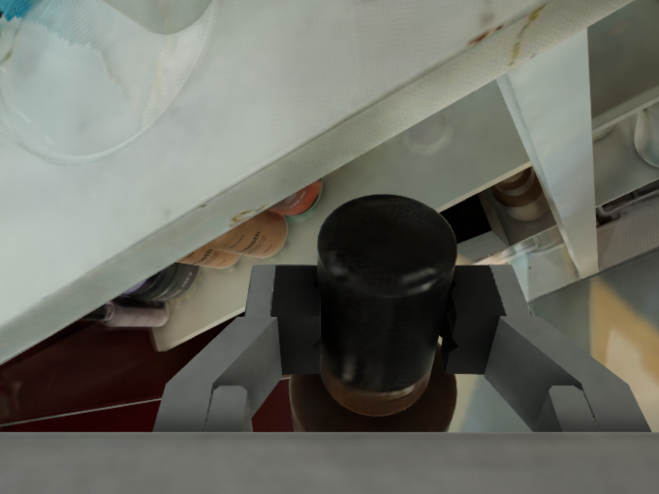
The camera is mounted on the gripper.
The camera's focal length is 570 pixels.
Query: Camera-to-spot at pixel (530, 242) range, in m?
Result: Around 1.151 meters
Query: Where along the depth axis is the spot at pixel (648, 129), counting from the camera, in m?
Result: Around 0.684 meters
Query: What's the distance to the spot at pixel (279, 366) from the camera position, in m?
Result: Around 0.117 meters
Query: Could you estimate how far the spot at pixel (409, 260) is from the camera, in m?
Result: Around 0.104 meters
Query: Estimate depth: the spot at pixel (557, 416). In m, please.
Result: Around 0.090 meters
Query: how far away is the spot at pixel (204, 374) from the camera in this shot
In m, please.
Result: Around 0.097 meters
